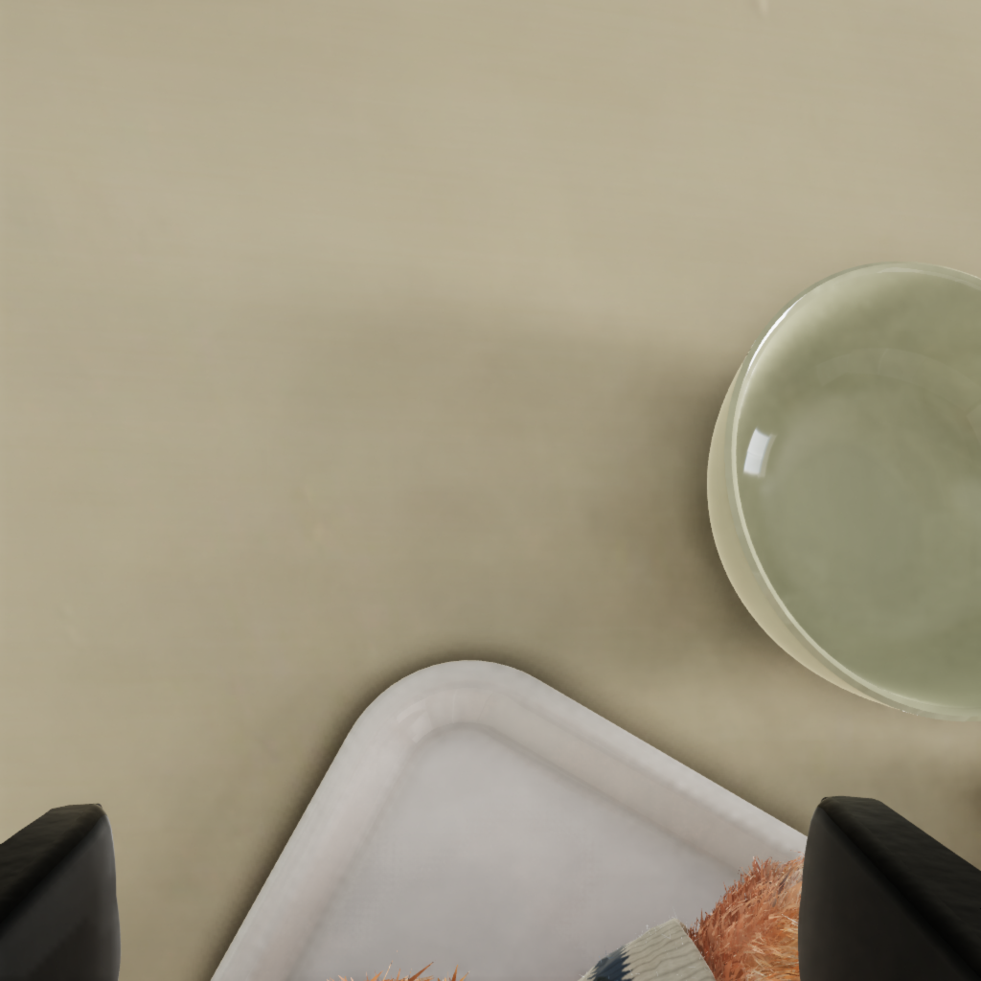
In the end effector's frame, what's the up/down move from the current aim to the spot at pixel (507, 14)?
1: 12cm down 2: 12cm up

2

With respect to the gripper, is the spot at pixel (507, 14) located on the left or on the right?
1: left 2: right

2

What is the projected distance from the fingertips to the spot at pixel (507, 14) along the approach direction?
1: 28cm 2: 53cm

1

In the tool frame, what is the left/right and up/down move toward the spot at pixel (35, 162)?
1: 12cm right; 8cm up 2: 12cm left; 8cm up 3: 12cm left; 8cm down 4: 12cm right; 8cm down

2

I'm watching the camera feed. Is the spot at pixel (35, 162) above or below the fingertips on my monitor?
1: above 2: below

1

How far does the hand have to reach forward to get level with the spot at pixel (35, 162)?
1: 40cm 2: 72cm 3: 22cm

3

